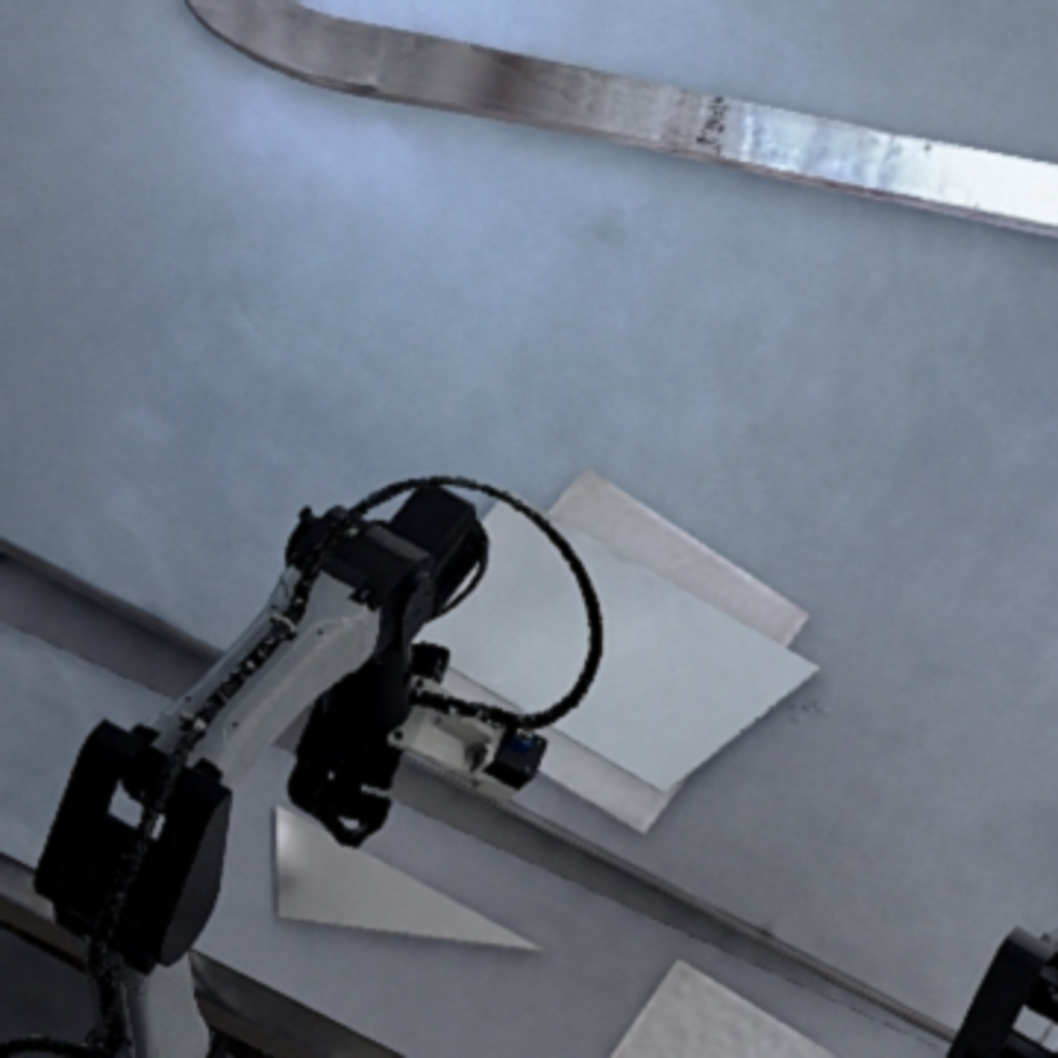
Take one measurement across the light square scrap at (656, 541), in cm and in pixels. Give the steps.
Physical span ≈ 19.2 cm
Opposite edges: (567, 490), (803, 625)
Span in pixels = √((803 − 567)² + (625 − 490)²) = 272 px
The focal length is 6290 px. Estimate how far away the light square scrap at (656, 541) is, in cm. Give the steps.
Depth = focal length × physical span / span in pixels = 6290 × 19.2 / 272 = 444.0 cm
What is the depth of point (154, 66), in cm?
449.4
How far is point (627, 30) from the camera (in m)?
4.54
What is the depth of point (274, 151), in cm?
446.1
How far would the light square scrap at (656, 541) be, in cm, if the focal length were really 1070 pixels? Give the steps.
Depth = focal length × physical span / span in pixels = 1070 × 19.2 / 272 = 75.5 cm
